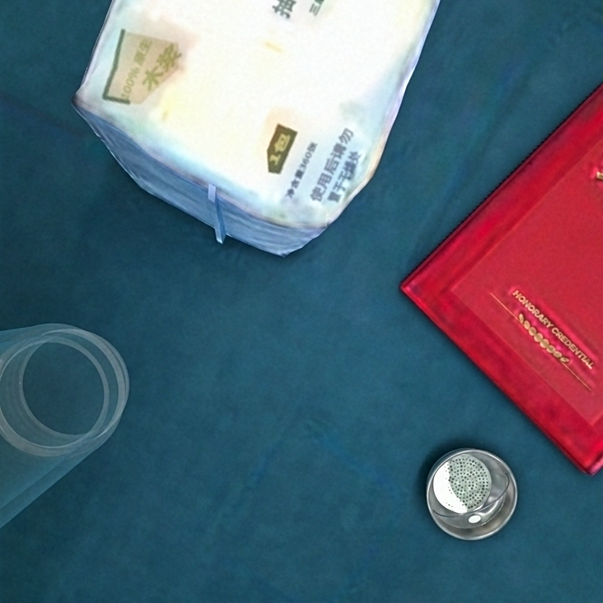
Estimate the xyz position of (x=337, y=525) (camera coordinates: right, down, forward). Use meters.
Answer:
(0.021, 0.133, 0.273)

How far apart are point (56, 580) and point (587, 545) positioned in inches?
12.41

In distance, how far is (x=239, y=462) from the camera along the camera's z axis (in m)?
0.271

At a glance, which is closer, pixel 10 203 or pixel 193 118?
pixel 193 118

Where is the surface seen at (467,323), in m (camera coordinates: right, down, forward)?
(0.093, 0.013, 0.259)

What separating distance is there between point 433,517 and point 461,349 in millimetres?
95

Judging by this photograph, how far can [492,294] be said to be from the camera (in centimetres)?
25.9

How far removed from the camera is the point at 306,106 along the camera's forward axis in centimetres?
17.1

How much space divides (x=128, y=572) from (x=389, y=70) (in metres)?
0.297

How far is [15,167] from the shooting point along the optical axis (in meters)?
0.262

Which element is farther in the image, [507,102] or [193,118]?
[507,102]

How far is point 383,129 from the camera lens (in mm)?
179

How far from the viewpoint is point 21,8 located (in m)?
0.259

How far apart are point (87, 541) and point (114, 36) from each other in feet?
0.868

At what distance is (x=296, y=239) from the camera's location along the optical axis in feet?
0.699

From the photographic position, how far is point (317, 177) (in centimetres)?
17.5
